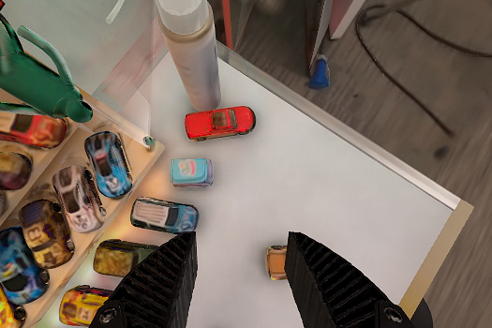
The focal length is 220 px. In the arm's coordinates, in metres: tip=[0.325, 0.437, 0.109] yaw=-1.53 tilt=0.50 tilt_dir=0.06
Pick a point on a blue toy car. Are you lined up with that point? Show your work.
Blue toy car: at (30, 280)
Going straight down, the gripper lands at: (236, 224)
Error right in the picture ≈ -0.184 m
Error up in the picture ≈ -0.045 m
Picture right, in the arm's axes = (cos(yaw), sin(yaw)) = (cos(-1.53), sin(-1.53)) = (0.041, -0.999)
Picture up, in the arm's axes = (-sin(yaw), cos(yaw)) = (0.999, 0.041)
Move = error right × picture right + error up × picture up = -0.184 × (0.041, -0.999) + (-0.045) × (0.999, 0.041) = (-0.052, 0.182) m
Target = tip + move = (0.325, 0.437) + (-0.052, 0.182) = (0.273, 0.619) m
Length of the move = √((-0.052)² + 0.182²) = 0.189 m
Lined up (within 0.02 m)? 0.189 ≥ 0.02, so no
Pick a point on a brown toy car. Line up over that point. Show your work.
Brown toy car: at (54, 235)
Going straight down, the gripper lands at: (236, 224)
Error right in the picture ≈ -0.165 m
Error up in the picture ≈ -0.006 m
Picture right, in the arm's axes = (cos(yaw), sin(yaw)) = (cos(-1.53), sin(-1.53)) = (0.041, -0.999)
Picture up, in the arm's axes = (-sin(yaw), cos(yaw)) = (0.999, 0.041)
Move = error right × picture right + error up × picture up = -0.165 × (0.041, -0.999) + (-0.006) × (0.999, 0.041) = (-0.013, 0.165) m
Target = tip + move = (0.325, 0.437) + (-0.013, 0.165) = (0.312, 0.602) m
Length of the move = √((-0.013)² + 0.165²) = 0.166 m
Already lined up (within 0.02 m)? 0.166 ≥ 0.02, so no
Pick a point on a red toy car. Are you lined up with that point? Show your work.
Red toy car: at (210, 127)
Going straight down, the gripper lands at: (236, 224)
Error right in the picture ≈ -0.026 m
Error up in the picture ≈ 0.097 m
Picture right, in the arm's axes = (cos(yaw), sin(yaw)) = (cos(-1.53), sin(-1.53)) = (0.041, -0.999)
Picture up, in the arm's axes = (-sin(yaw), cos(yaw)) = (0.999, 0.041)
Move = error right × picture right + error up × picture up = -0.026 × (0.041, -0.999) + 0.097 × (0.999, 0.041) = (0.096, 0.030) m
Target = tip + move = (0.325, 0.437) + (0.096, 0.030) = (0.421, 0.467) m
Length of the move = √(0.096² + 0.030²) = 0.101 m
Lined up (within 0.02 m)? 0.101 ≥ 0.02, so no
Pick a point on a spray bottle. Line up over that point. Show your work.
Spray bottle: at (183, 51)
Going straight down, the gripper lands at: (236, 224)
Error right in the picture ≈ -0.036 m
Error up in the picture ≈ 0.122 m
Picture right, in the arm's axes = (cos(yaw), sin(yaw)) = (cos(-1.53), sin(-1.53)) = (0.041, -0.999)
Picture up, in the arm's axes = (-sin(yaw), cos(yaw)) = (0.999, 0.041)
Move = error right × picture right + error up × picture up = -0.036 × (0.041, -0.999) + 0.122 × (0.999, 0.041) = (0.120, 0.041) m
Target = tip + move = (0.325, 0.437) + (0.120, 0.041) = (0.445, 0.478) m
Length of the move = √(0.120² + 0.041²) = 0.127 m
Already lined up (within 0.02 m)? 0.127 ≥ 0.02, so no
